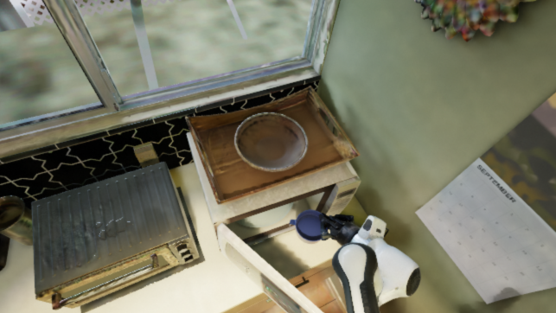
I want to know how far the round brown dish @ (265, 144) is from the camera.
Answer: Approx. 1014 millimeters
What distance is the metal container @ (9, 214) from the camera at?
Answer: Approx. 1001 millimeters
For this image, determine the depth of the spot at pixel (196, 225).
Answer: Approx. 1149 millimeters
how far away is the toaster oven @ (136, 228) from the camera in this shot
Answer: Approx. 865 millimeters
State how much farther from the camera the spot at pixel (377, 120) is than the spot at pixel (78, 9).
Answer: Approx. 223 millimeters
